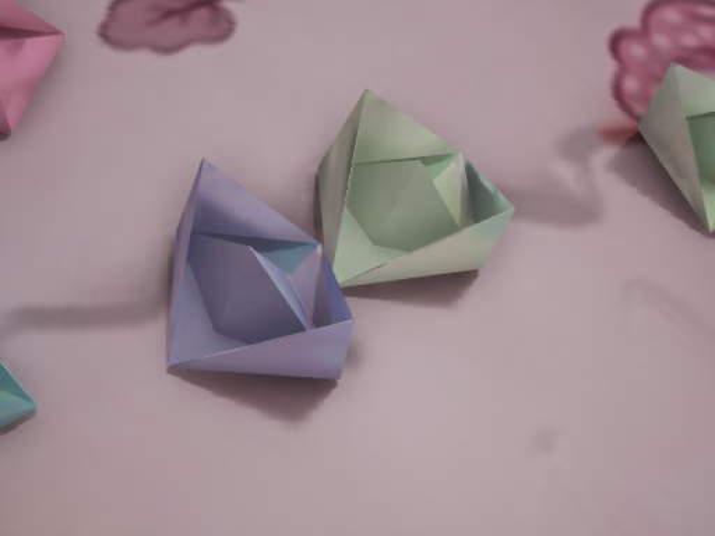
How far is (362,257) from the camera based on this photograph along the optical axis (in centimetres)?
19.2

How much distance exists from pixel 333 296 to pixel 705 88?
126 millimetres

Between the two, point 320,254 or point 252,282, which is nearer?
point 252,282

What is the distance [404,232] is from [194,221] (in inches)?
2.01

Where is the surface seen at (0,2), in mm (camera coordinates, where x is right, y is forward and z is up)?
(-96, 208, 72)

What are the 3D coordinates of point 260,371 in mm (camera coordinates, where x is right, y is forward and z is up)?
(-22, 171, -23)

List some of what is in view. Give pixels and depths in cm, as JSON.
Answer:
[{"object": "green paper boat", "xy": [418, 179], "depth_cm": 18.1}, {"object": "lavender paper boat", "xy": [252, 261], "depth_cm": 16.1}]

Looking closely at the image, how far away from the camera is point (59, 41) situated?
0.707ft

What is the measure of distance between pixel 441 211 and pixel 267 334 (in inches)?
2.03

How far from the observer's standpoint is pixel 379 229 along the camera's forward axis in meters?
0.192

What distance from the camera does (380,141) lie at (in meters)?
0.199

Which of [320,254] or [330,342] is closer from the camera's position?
[330,342]

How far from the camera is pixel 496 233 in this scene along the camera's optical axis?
0.590ft

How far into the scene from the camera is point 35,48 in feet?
0.658

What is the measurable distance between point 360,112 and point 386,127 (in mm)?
17

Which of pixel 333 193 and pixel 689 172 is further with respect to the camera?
pixel 689 172

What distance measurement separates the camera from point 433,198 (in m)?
0.184

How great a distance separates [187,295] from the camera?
180 millimetres
